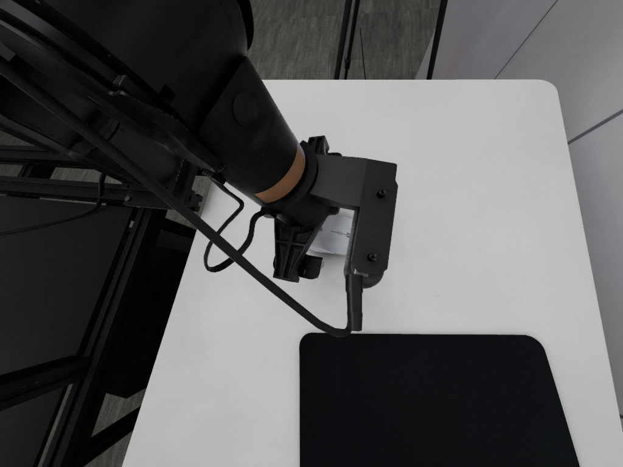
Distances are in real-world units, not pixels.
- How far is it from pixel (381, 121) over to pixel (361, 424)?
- 47.7 cm
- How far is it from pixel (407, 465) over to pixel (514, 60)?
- 92.2 cm
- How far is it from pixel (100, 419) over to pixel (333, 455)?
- 152.1 cm
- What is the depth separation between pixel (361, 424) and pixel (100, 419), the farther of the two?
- 73.5 cm
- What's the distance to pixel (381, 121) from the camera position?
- 35.3 cm
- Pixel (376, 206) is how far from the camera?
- 12.9 cm
